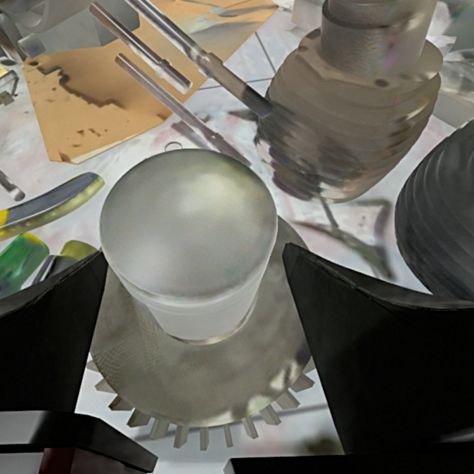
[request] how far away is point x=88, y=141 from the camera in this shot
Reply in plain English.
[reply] Maybe 29.8 cm.
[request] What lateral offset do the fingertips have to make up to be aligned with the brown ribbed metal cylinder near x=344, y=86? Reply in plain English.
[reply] Should be 10.3 cm to the right.
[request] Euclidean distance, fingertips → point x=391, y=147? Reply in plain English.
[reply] 16.0 cm in a straight line.
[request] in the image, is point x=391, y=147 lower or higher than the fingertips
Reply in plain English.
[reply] Point x=391, y=147 is higher in the image.
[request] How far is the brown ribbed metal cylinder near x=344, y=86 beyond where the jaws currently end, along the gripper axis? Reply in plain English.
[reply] 10.8 cm ahead.
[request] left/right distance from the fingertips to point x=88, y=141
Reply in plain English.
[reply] My estimate is 9.8 cm to the left.
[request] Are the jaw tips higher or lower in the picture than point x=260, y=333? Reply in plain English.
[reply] The jaw tips are higher in the picture.
